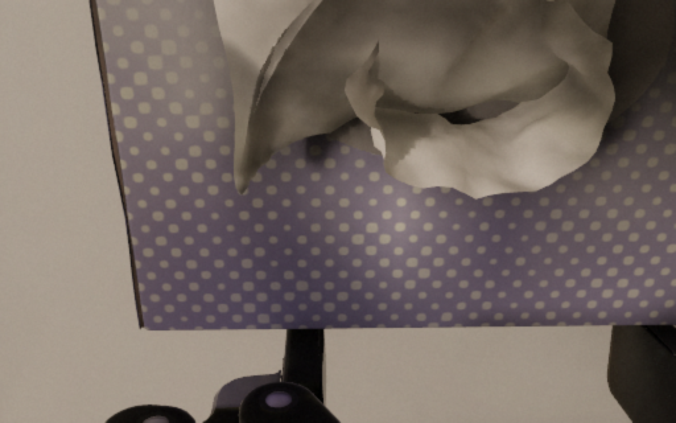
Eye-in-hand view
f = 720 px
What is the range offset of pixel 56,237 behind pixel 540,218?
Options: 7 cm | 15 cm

15 cm

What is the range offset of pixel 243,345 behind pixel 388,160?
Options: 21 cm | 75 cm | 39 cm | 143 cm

21 cm

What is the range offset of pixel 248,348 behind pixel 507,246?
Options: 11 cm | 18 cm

18 cm

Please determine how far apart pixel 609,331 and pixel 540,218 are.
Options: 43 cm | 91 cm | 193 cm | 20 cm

20 cm

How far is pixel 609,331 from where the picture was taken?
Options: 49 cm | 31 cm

31 cm

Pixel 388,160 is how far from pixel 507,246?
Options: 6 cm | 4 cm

4 cm

